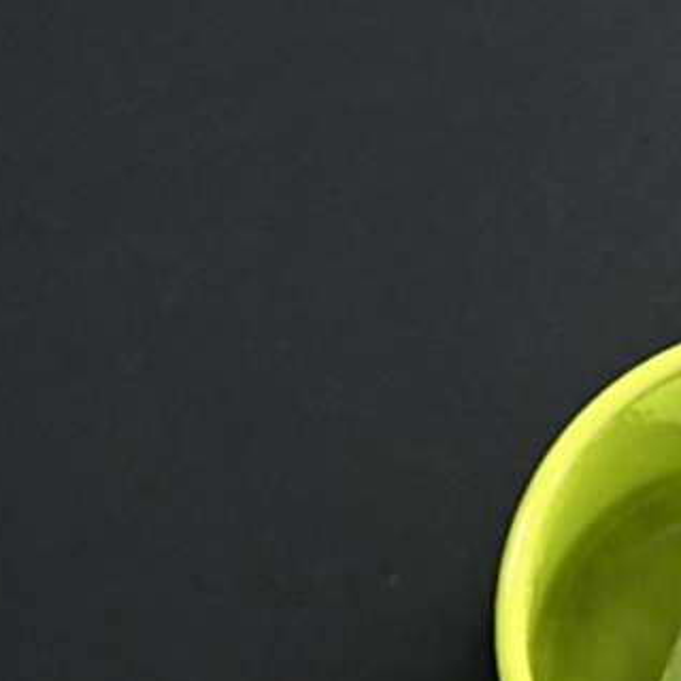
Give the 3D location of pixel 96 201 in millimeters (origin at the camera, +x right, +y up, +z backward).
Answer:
(-49, 28, -358)

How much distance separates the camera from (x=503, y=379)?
13.33 inches

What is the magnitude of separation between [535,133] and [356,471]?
78 millimetres

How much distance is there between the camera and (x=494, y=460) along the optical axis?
334mm

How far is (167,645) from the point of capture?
331 mm

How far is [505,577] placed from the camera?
23.3 cm

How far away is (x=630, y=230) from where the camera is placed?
13.56 inches

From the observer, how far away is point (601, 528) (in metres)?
0.312

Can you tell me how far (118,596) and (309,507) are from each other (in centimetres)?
4.0

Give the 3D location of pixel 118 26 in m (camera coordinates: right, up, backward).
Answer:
(-0.045, 0.064, -0.368)

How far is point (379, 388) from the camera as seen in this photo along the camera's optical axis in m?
0.341

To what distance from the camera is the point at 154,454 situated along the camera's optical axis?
342 mm

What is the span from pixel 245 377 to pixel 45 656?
66 mm

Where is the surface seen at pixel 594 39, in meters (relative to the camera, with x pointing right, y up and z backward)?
(0.052, 0.062, -0.357)

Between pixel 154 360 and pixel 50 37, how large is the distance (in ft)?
0.241

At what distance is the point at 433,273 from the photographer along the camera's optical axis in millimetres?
346
